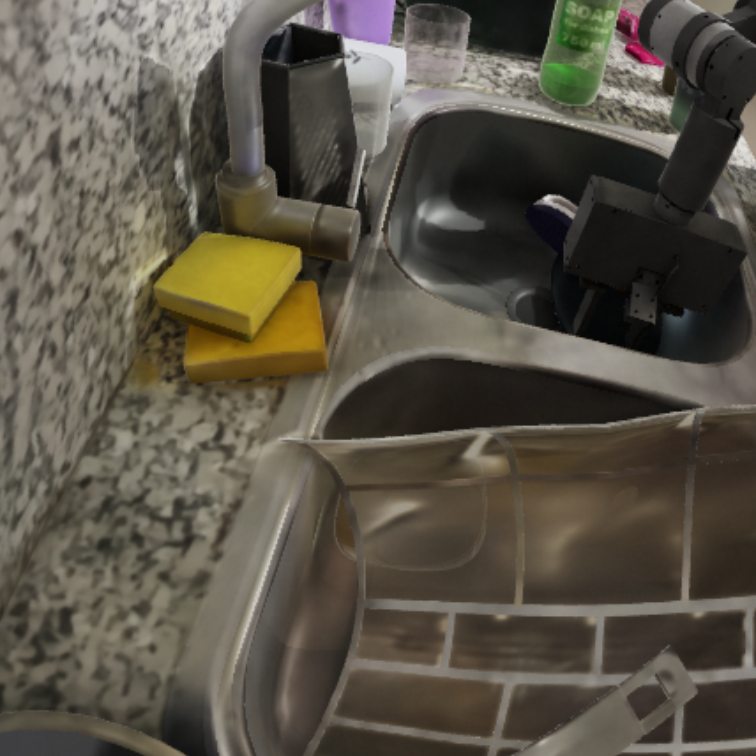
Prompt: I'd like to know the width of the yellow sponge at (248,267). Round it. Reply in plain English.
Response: To fit around the yellow sponge at (248,267), the fingers should spread 9 centimeters.

